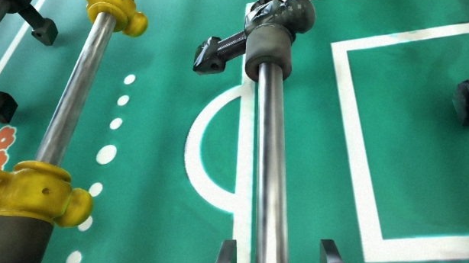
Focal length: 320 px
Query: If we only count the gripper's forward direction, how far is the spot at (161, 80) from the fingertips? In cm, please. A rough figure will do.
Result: 18
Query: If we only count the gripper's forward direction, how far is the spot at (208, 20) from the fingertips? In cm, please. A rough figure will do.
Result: 22
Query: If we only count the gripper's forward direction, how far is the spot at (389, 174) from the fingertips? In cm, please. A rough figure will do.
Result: 7
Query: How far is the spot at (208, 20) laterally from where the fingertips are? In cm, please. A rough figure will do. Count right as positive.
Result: -8
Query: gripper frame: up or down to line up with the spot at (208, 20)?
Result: up
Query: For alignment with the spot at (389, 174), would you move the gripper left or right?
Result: right
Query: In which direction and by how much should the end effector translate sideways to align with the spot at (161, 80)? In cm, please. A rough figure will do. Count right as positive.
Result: -12
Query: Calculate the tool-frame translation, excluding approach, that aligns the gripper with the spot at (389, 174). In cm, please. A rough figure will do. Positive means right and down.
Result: [8, -3]
